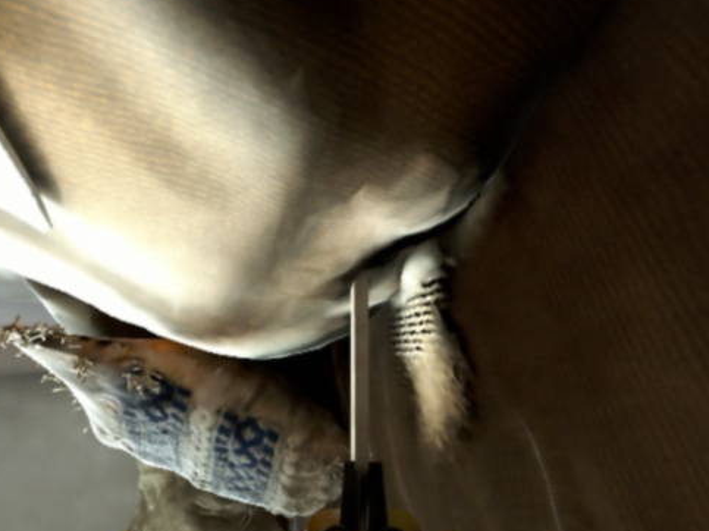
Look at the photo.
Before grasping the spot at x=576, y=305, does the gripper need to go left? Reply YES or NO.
NO
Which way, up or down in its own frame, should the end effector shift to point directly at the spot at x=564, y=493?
Down
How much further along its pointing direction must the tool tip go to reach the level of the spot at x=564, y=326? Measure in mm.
18 millimeters
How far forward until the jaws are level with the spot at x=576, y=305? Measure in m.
0.015 meters
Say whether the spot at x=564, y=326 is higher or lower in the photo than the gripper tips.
Higher
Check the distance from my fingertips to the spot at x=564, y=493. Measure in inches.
4.1 inches
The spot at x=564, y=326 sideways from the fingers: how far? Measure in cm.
Right 10.4 centimeters
